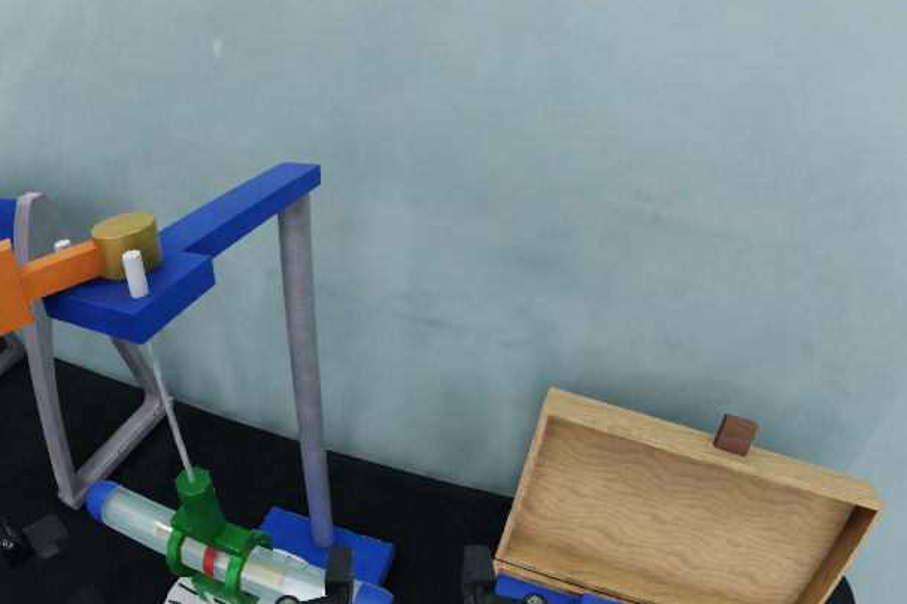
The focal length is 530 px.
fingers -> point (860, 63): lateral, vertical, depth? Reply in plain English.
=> About 0.274 metres to the right, 0.225 metres up and 0.095 metres forward.
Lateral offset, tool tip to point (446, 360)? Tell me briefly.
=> Should be 0.040 metres to the right.
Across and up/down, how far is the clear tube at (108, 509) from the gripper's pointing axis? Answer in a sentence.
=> The in-plane displacement from the gripper axis to the clear tube at (108, 509) amounts to 0.155 metres to the left and 0.032 metres down.
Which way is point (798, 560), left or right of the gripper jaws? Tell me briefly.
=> Confirmed: right.
